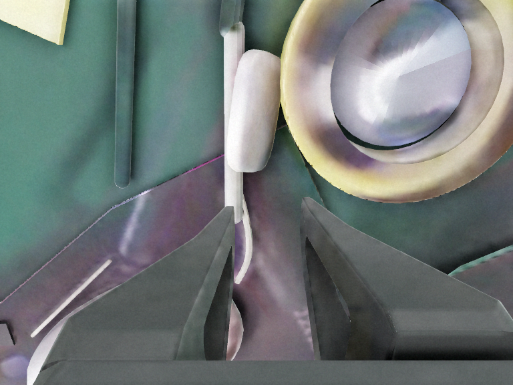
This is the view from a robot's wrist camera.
gripper lateral delta to the thin pale stick at <43, 325> - Left: 11.7cm
lateral gap from the fingertips to the dark pen at <125, 99> - Left: 5.8cm
fingertip-to-yellow tape roll at <452, 159> distance - 8.0cm
the thin pale stick at <43, 325> distance to camera - 19.3cm
